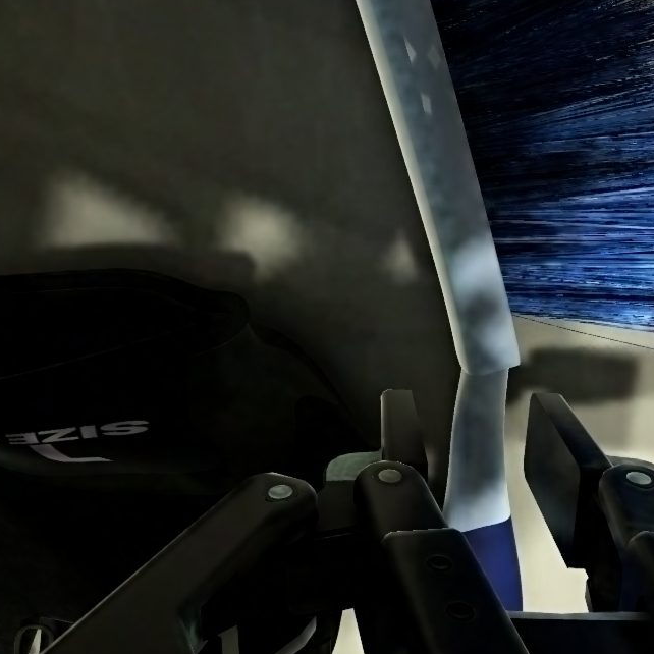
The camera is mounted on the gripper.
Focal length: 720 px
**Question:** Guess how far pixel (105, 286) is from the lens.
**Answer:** 6.2in

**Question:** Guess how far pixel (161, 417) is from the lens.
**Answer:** 5.8in

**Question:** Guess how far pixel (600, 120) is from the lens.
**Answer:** 5.5in

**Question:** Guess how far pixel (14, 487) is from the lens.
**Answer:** 7.2in

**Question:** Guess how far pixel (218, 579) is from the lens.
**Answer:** 3.8in

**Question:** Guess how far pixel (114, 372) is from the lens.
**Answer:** 5.6in

